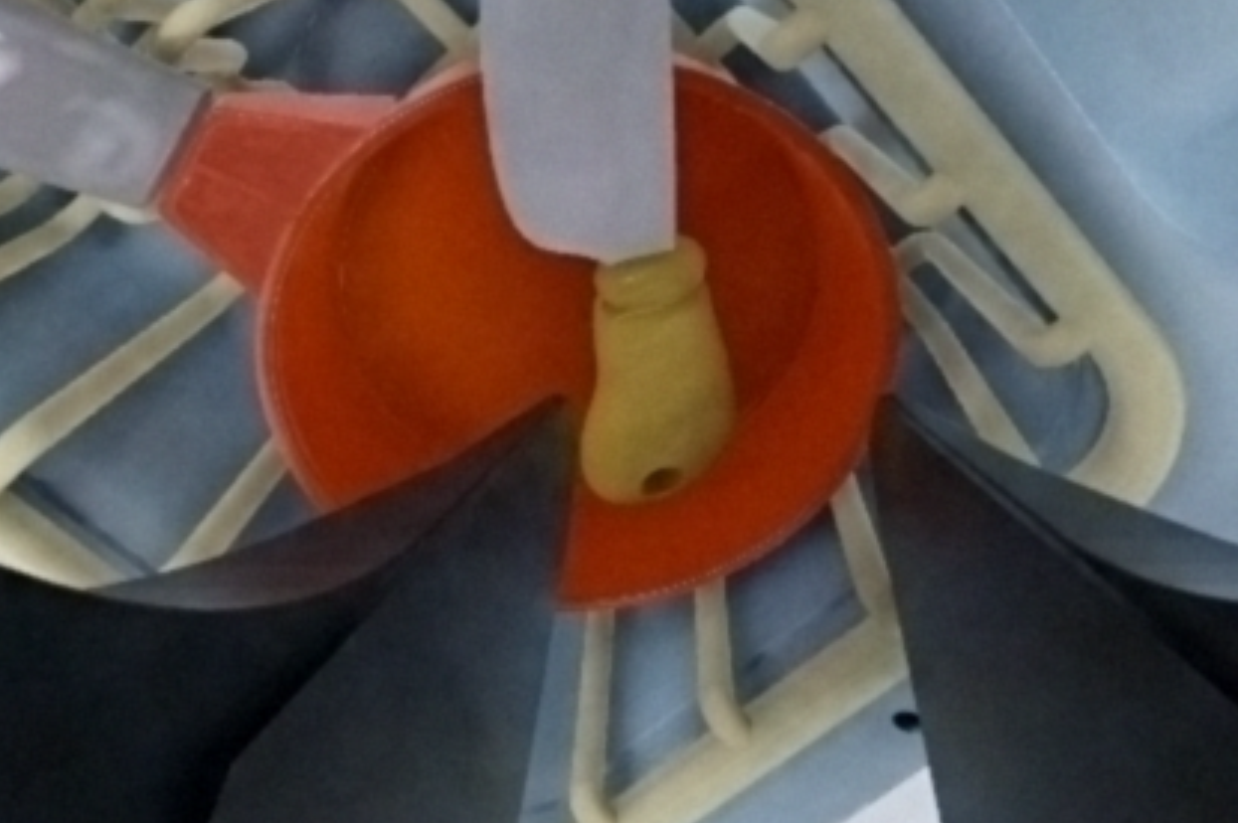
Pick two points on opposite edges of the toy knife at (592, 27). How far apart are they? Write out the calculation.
True size ≈ 2.1 cm
Opposite edges: (480, 38), (670, 21)
Size in pixels = √((670 − 480)² + (38 − 21)²) = 191 px
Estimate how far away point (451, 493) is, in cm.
8.3
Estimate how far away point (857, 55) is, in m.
0.107
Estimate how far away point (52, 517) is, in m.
0.137
